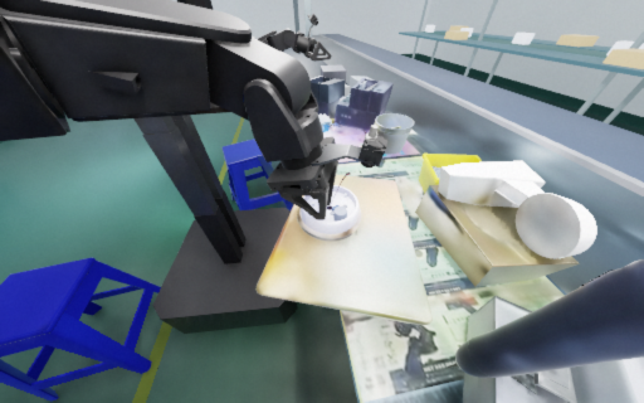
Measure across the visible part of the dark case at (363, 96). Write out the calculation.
Real size ~ 20.7 cm
Endpoints: (355, 128), (369, 79)
Size in pixels = sqrt((369 - 355)**2 + (128 - 79)**2) = 51 px
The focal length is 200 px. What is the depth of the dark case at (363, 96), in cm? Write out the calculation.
Depth = focal length * real size / size in pixels = 200 * 20.7 / 51 = 81.2 cm
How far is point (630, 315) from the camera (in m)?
0.105
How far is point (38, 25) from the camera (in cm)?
11.5
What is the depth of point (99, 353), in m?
0.748
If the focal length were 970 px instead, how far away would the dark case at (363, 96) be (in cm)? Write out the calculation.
Depth = focal length * real size / size in pixels = 970 * 20.7 / 51 = 393.7 cm
